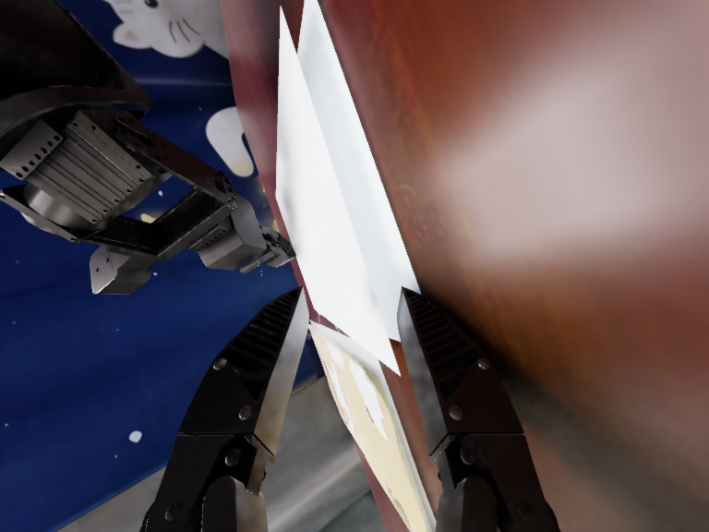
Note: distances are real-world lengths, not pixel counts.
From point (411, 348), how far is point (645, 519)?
0.074m

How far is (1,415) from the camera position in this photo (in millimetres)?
310

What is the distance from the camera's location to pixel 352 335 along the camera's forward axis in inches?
7.83

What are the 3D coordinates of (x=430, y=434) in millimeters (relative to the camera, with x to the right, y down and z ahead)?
(27, 59, 78)

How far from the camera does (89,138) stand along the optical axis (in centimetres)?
12.8

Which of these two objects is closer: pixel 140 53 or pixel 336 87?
pixel 336 87

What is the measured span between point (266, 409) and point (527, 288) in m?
0.092

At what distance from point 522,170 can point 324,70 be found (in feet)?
0.412

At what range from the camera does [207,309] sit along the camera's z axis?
1.369 feet

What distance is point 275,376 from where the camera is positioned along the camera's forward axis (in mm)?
79

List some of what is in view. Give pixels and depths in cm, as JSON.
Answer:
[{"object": "tan folder", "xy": [403, 502], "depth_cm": 22.5}]

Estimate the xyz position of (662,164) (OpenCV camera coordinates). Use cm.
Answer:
(5.7, -1.9, 4.1)

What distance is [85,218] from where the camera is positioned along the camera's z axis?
0.150m

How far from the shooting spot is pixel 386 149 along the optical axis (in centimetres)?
10.5

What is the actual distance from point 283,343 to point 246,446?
0.032 meters

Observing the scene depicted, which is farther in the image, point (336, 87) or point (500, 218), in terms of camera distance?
point (336, 87)

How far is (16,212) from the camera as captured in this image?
34.5 centimetres

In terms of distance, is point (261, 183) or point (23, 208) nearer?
point (23, 208)
